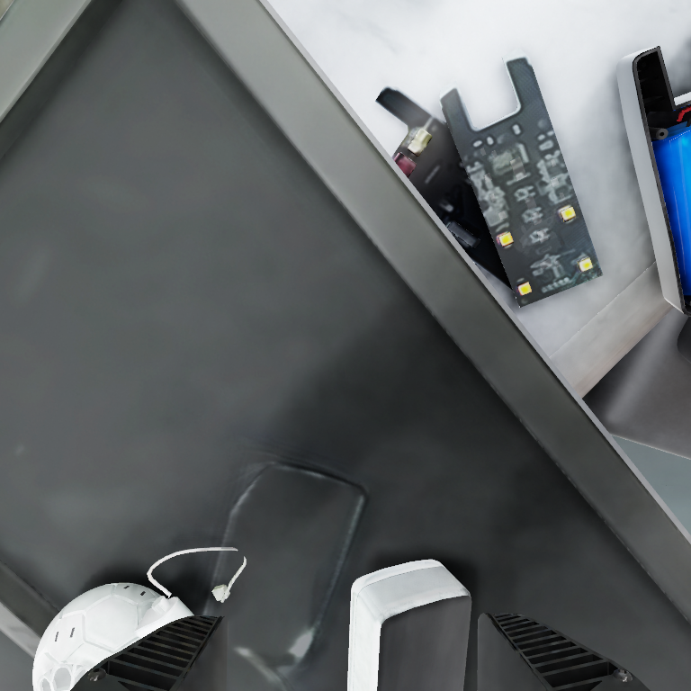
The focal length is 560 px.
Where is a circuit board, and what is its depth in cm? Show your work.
Position in the image: (542, 201)
Opposite edges: (475, 195), (563, 160)
Span in the image = sqrt((563 - 475)^2 + (195 - 160)^2) = 95 px
Actual span ≈ 3.9 cm
Distance = focal length * actual span / span in the image = 560 * 3.9 / 95 = 23.0 cm
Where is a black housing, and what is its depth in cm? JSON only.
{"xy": [686, 170], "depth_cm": 21.9}
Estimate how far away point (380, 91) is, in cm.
24.8
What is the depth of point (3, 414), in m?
0.251
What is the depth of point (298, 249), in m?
0.205
